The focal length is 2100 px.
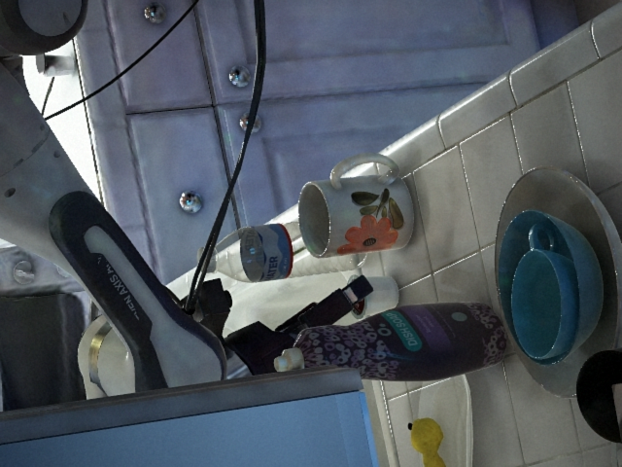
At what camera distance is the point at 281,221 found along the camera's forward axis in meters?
2.575

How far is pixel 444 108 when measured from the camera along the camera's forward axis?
3433 millimetres

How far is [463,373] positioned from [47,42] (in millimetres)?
524

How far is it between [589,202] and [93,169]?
4.621 ft

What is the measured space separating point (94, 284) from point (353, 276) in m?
0.397

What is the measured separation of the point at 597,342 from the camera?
1.940 metres

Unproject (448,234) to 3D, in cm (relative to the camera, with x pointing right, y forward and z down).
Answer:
(14.4, 219.4, 0.2)

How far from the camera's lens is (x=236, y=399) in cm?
128.2

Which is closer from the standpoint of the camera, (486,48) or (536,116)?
(536,116)

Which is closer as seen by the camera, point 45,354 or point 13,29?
point 13,29

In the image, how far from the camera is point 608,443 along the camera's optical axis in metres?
1.954

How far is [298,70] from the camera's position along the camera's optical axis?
10.973ft

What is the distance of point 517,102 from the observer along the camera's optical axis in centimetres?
203.8

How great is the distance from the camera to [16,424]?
122.3 cm

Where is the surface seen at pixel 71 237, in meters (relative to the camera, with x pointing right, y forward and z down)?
(-0.227, 1.990, 0.004)

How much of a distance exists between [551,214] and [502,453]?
0.941 ft

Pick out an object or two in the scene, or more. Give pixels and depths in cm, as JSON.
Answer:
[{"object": "purple soap bottle", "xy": [470, 336], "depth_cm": 208.5}, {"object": "white mug", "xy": [328, 223], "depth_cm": 230.1}]
